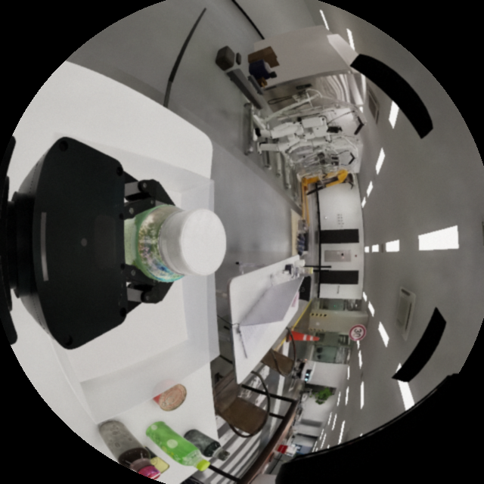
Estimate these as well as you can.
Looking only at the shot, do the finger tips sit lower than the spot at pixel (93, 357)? No.
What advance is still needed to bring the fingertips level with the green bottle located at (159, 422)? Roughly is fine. 3 centimetres along the approach axis.
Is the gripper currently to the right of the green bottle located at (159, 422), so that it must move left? yes
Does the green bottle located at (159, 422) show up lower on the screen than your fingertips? Yes.
